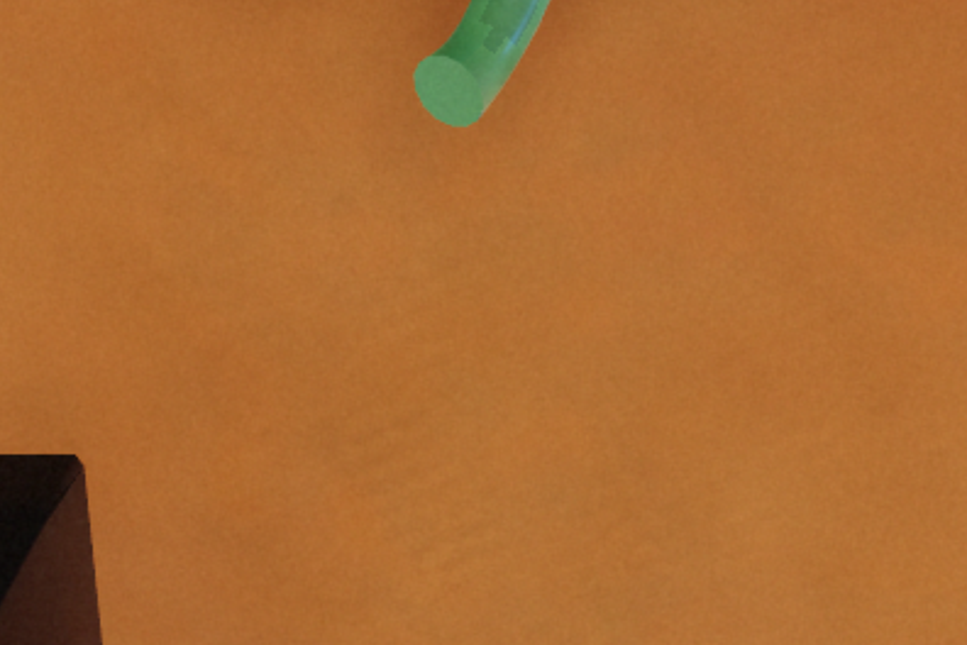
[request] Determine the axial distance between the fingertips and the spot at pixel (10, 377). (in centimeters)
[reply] 10.0
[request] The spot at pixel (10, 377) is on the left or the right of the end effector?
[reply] left
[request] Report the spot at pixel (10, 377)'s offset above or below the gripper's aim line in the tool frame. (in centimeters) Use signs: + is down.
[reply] 5.0
